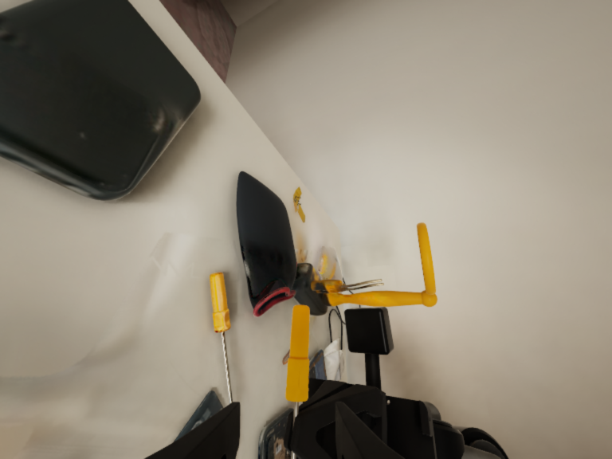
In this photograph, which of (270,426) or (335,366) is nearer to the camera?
(270,426)

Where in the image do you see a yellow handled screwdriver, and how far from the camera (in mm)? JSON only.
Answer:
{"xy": [217, 287], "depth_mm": 209}

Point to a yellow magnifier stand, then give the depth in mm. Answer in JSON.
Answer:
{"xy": [305, 292], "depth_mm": 339}

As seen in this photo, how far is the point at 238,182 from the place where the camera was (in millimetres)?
263

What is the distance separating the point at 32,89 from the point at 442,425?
1.278ft

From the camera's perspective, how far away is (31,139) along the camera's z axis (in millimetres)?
109

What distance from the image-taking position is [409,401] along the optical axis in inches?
6.91

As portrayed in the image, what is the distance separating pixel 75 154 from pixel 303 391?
0.18 meters

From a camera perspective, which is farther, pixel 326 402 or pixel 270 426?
pixel 270 426

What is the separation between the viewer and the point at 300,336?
137 millimetres

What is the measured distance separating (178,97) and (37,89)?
91 mm

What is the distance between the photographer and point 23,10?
4.49 inches

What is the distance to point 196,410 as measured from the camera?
0.18m

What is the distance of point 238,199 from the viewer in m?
0.25

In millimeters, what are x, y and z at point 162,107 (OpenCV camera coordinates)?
(-111, -94, 175)

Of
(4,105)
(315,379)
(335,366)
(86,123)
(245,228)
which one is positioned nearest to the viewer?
(4,105)

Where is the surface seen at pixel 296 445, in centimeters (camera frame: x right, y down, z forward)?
(-0.5, 11.1, 11.6)

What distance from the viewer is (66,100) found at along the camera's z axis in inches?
4.83

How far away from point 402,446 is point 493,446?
0.15 metres
